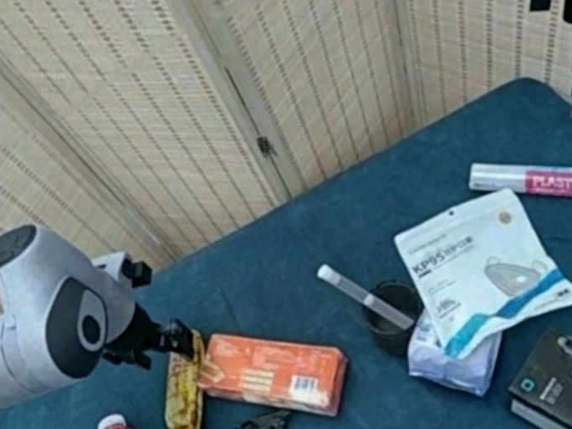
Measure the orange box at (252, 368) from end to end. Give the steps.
Physical size ≈ 22.7 cm
Edges: (203, 361), (341, 383)
Size in the image = √((341 - 203)² + (383 - 361)²) = 140 px
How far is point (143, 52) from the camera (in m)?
0.816
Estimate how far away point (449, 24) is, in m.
1.133
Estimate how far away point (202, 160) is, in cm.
102.8
